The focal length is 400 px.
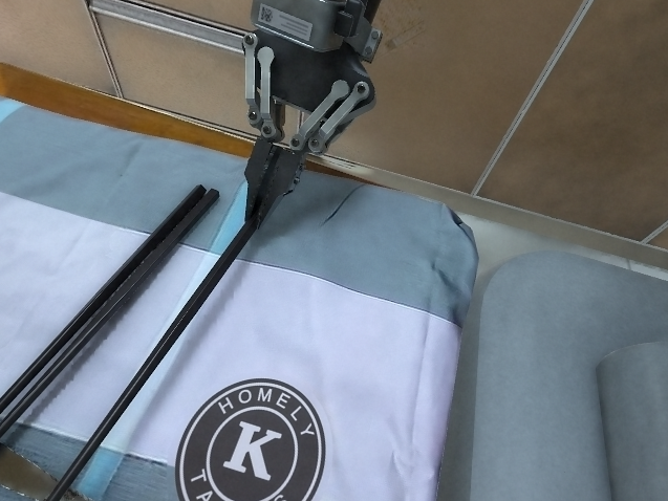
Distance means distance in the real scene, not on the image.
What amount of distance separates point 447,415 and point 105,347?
22.6 cm

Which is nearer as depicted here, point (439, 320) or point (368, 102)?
point (368, 102)

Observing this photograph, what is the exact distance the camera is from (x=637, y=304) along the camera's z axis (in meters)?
0.51

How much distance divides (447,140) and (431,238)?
529 millimetres

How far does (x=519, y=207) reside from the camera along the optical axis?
870 mm

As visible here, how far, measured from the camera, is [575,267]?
21.44 inches

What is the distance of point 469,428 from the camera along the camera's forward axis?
438mm

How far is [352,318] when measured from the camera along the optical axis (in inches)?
11.07

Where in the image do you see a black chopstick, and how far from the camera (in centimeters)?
(84, 458), 20.2 centimeters

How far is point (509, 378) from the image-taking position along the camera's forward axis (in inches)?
17.58

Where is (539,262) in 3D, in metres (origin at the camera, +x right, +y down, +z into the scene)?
(0.302, 0.017, 0.552)

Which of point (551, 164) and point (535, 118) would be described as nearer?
point (535, 118)

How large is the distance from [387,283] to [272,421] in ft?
0.40

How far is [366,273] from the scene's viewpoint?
0.30 meters

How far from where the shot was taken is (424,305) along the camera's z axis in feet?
0.95

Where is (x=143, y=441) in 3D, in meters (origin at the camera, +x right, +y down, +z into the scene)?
(-0.106, 0.109, 0.240)

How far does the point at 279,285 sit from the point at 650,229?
91.8 cm

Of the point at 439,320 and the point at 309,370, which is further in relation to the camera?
the point at 439,320
